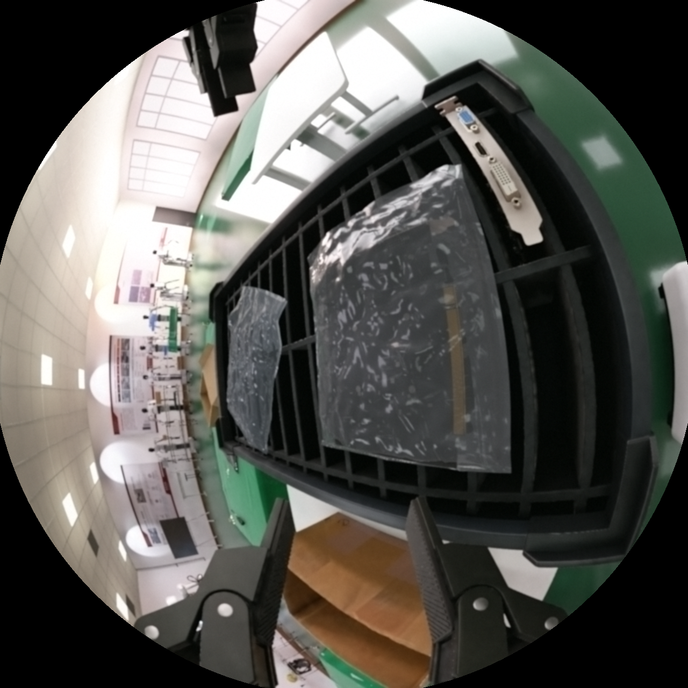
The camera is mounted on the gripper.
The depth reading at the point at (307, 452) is 26 cm.
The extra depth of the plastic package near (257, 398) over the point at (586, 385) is 21 cm.
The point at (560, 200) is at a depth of 10 cm.
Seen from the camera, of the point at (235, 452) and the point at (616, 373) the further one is the point at (235, 452).
